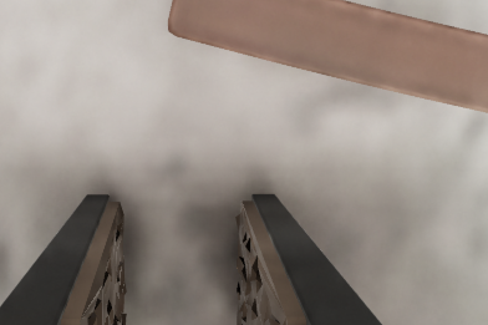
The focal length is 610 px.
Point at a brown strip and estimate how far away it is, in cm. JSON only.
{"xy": [201, 0], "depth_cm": 10.2}
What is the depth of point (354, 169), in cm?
10.6
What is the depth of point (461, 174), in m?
0.106
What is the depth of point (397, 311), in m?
0.109
